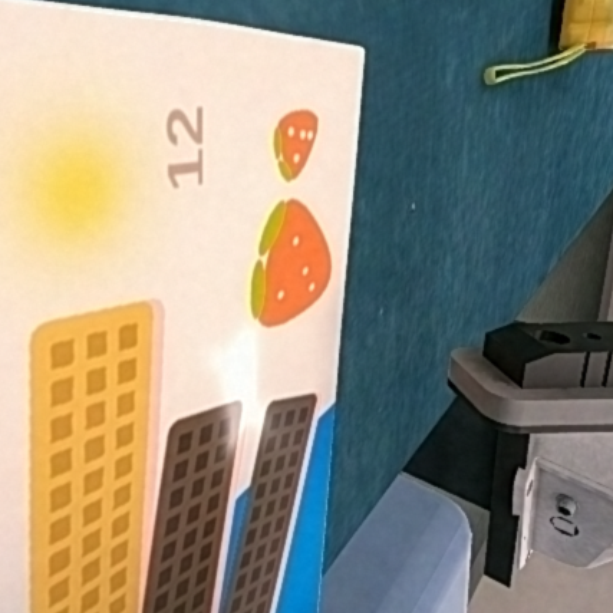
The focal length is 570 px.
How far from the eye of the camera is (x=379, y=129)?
248mm

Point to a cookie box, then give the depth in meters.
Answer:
(106,408), 0.083 meters

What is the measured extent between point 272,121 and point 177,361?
0.149ft

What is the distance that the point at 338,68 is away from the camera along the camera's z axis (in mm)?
114

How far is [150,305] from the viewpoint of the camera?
0.279ft

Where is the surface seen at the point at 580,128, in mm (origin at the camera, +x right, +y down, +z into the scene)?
(231, -166, 563)

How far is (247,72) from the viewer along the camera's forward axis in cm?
9.2

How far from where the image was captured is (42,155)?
6.3 cm

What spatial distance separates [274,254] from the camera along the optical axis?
11.1 centimetres

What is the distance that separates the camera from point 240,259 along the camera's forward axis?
0.10 metres

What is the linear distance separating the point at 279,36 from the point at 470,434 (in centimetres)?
56.3

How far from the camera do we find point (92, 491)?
0.08 metres

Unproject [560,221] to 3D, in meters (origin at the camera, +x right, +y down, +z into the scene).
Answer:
(0.219, -0.085, 0.582)

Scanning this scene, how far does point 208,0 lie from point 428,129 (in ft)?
0.54

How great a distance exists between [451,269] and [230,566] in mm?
269
